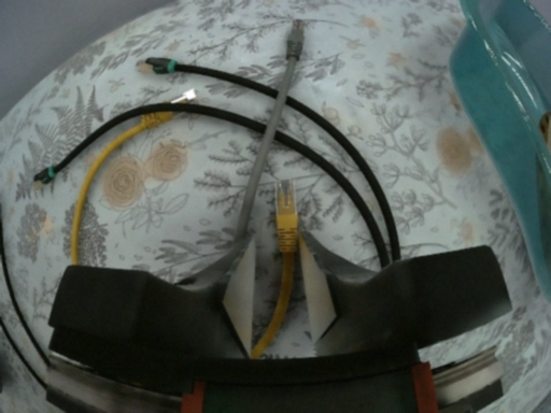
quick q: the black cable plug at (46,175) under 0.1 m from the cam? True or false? False.
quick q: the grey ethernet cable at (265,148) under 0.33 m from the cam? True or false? True.
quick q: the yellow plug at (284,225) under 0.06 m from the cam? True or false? False.
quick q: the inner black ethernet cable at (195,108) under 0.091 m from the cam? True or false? False.
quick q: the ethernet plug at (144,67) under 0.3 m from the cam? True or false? True.
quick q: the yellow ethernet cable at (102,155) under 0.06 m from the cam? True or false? False.
